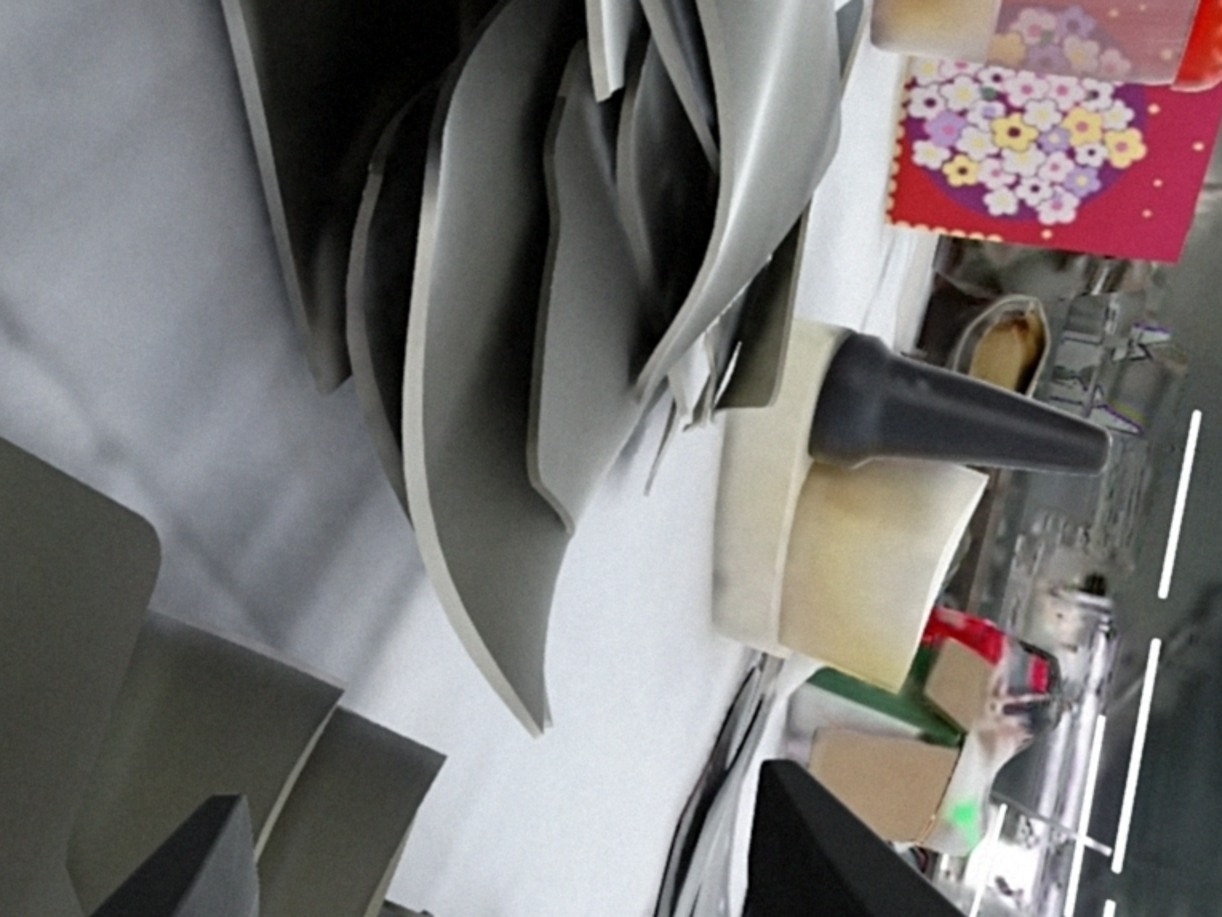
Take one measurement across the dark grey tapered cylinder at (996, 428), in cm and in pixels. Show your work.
Real span ≈ 13.4 cm
Opposite edges: (819, 393), (1110, 451)
Span in pixels = √((1110 − 819)² + (451 − 393)²) = 297 px
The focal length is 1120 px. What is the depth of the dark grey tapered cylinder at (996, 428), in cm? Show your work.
Depth = focal length × real span ÷ span in pixels = 1120 × 13.4 ÷ 297 = 50.5 cm
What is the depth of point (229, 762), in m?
0.180
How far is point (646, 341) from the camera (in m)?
0.256
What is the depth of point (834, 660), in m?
0.612
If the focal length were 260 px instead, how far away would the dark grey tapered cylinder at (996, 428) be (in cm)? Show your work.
Depth = focal length × real span ÷ span in pixels = 260 × 13.4 ÷ 297 = 11.7 cm
